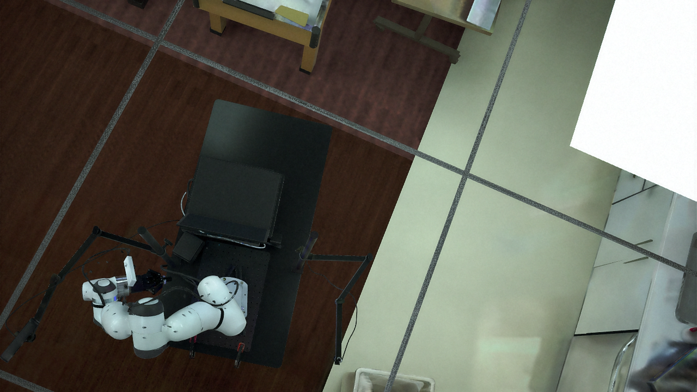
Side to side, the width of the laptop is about 0.37 metres.
